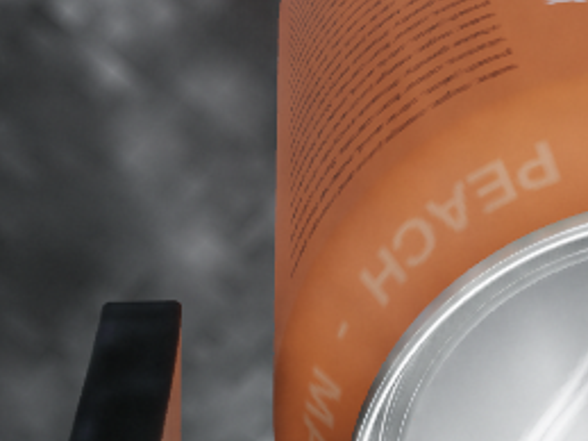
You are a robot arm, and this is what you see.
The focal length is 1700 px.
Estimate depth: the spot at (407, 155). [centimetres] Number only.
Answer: 14.7
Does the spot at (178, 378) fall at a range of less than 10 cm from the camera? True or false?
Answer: false
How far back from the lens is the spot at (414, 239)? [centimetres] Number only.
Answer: 14.2
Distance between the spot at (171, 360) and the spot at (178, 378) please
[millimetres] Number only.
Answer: 9
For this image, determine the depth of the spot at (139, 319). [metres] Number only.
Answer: 0.149
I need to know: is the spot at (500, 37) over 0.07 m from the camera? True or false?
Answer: true
